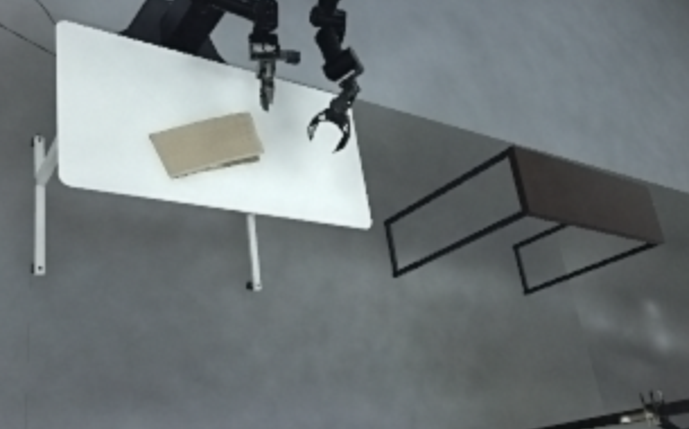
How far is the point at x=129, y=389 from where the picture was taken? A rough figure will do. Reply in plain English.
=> It's roughly 8 ft from the lens.
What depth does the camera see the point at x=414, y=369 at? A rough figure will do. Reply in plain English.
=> Depth: 12 ft.
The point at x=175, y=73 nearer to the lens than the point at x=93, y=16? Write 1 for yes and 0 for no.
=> 1
